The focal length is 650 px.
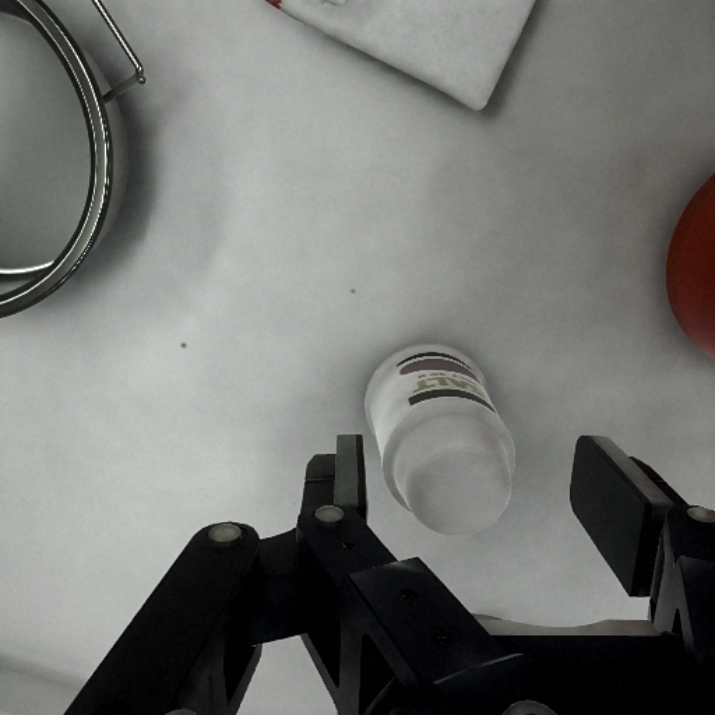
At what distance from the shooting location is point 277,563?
0.376 feet

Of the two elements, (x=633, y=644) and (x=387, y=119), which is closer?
(x=633, y=644)

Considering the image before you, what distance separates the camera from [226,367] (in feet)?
0.765

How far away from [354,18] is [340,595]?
16.6cm

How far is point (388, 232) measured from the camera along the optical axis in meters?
0.221

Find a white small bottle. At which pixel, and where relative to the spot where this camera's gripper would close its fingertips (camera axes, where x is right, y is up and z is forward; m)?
(429, 386), offset (-0.006, 0.019, 0.029)

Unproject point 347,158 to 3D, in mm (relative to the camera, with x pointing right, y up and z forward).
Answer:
(-3, 66, 214)

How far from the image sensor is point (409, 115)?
8.29 inches

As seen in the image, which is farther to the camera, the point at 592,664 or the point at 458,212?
the point at 458,212

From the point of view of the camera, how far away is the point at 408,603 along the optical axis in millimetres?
89

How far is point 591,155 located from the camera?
216 millimetres

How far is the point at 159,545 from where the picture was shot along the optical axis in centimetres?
25.5

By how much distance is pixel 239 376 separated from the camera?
0.769 ft

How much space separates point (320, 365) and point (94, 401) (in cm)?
8.3

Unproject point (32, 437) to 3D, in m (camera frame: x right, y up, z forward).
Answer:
(-0.120, -0.030, 0.239)

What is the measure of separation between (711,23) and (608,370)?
0.118 m

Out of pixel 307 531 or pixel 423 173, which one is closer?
pixel 307 531

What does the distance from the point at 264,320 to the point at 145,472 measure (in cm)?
7.6
